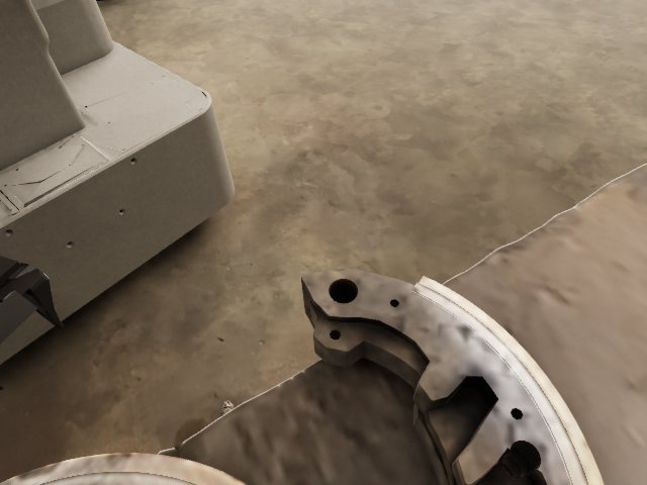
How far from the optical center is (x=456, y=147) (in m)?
0.96

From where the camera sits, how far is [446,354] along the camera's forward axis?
0.11m

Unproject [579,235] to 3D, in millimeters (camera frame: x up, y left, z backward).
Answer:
(2, -93, -161)

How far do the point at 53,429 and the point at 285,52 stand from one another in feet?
3.49

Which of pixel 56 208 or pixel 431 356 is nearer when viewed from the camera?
pixel 431 356

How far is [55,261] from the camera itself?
594 mm

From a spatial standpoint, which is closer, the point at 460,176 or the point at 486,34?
the point at 460,176

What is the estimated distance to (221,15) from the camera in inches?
56.57

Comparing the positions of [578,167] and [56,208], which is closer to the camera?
[56,208]

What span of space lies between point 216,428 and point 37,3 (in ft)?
2.59

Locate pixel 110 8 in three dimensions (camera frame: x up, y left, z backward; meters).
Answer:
(0.793, 0.721, -1.509)

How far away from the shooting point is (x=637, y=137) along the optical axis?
0.95m

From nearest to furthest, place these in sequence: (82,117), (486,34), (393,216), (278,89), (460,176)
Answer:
(82,117), (393,216), (460,176), (278,89), (486,34)

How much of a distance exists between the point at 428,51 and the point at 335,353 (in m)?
1.28

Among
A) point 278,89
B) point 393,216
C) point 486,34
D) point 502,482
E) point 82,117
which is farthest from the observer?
point 486,34

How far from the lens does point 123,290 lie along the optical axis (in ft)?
2.45

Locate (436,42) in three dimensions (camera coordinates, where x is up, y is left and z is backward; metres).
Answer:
(0.566, -0.319, -1.262)

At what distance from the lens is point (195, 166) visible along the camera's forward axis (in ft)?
2.28

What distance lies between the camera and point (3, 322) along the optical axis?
352 mm

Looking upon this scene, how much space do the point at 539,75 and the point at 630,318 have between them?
3.864ft

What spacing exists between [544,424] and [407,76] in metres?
1.16

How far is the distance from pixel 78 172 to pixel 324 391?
56.5 cm

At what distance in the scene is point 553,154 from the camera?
0.93m
